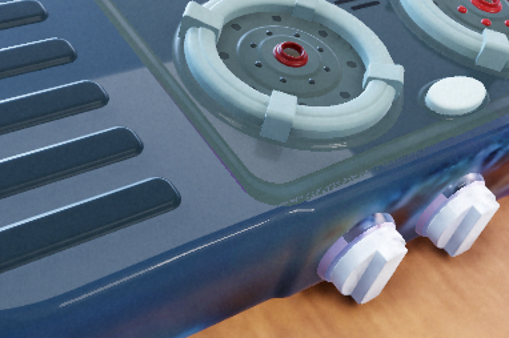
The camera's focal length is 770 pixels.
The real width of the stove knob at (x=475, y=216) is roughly 28mm.
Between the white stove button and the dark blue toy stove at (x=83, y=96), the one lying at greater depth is the white stove button.
